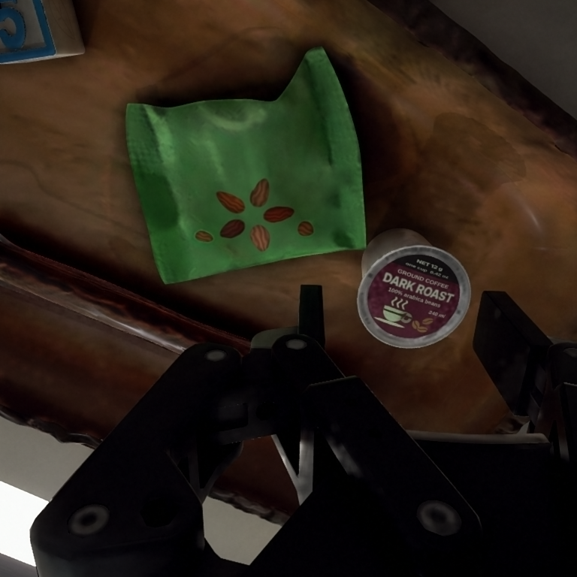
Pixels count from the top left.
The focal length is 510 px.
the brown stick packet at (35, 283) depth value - 255 millimeters.
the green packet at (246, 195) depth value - 230 millimeters.
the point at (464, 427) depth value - 282 millimeters.
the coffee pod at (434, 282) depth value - 221 millimeters.
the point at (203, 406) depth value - 102 millimeters.
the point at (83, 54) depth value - 227 millimeters.
